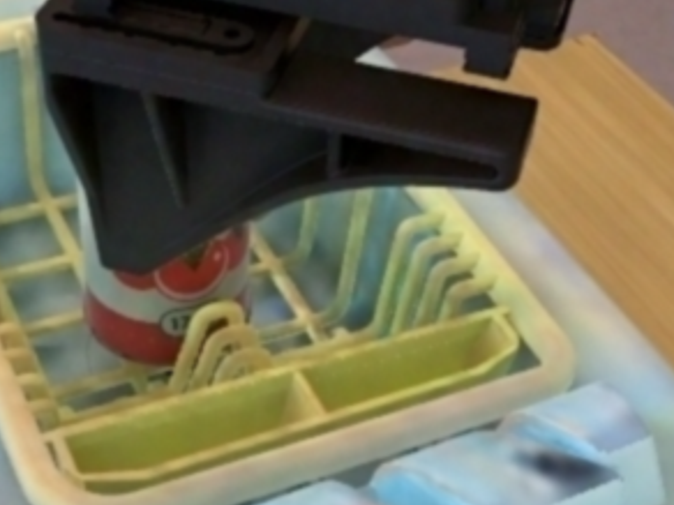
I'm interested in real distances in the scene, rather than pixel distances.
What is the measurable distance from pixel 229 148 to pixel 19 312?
13.0 cm

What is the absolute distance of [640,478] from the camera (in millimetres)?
301

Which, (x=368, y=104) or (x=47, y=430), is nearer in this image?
(x=368, y=104)

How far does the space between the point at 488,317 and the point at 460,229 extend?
3.2 cm

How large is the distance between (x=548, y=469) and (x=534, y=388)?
3.6 centimetres

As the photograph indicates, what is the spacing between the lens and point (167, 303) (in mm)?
358

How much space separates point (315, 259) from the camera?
43.7 centimetres

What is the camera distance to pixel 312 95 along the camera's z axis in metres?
0.275

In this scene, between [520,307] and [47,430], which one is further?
[520,307]

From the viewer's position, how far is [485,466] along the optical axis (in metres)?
0.290

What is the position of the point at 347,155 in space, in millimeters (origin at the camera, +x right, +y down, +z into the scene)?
(2, -20, 291)

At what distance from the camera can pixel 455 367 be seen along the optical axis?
1.160 ft

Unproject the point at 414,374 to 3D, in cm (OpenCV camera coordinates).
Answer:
(1.9, 3.0, 34.6)

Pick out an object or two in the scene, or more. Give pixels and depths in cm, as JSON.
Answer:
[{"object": "yellow dish rack", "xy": [171, 439], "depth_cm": 32.0}]

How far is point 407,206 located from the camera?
38.8 cm

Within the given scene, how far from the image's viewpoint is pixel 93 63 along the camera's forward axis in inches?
10.98

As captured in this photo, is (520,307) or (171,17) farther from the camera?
(520,307)

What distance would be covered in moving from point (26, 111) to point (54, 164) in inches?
1.03
